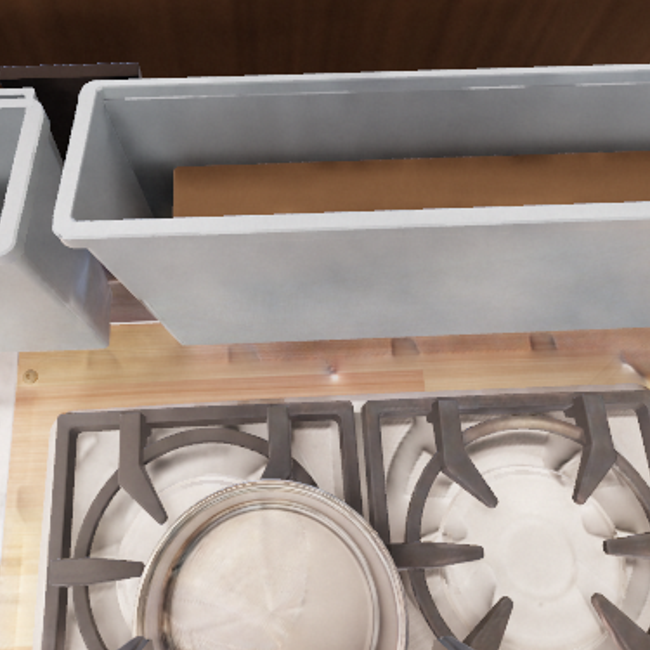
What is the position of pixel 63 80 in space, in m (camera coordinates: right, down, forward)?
(-0.072, -0.067, 0.166)

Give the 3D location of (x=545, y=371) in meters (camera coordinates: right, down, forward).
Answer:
(0.108, 0.024, 0.323)

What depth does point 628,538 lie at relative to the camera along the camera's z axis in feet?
0.877

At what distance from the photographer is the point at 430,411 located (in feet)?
0.950

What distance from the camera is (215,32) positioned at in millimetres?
326

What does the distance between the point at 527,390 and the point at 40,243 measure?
0.231 metres

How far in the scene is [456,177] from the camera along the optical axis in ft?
0.629

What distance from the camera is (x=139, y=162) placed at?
0.602ft

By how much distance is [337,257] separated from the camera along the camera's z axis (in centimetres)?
17.6

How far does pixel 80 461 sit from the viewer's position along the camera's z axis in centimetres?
27.4

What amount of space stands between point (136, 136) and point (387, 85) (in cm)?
7.0

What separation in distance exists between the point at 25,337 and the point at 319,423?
0.134 meters

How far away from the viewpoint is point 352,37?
0.339 metres

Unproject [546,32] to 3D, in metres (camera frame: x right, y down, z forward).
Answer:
(0.116, -0.156, 0.352)

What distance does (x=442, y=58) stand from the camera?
36.1cm
